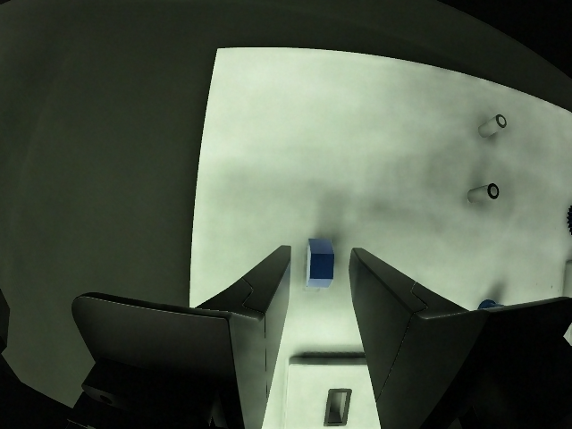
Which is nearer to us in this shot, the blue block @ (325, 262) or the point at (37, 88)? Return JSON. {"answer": "blue block @ (325, 262)"}
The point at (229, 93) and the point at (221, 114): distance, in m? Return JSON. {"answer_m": 0.013}
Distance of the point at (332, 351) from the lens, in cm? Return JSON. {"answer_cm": 12.8}
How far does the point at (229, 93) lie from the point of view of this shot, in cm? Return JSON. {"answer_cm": 13.9}
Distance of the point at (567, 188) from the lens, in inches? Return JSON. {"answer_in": 5.1}
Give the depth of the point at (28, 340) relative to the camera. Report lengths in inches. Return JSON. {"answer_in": 5.4}
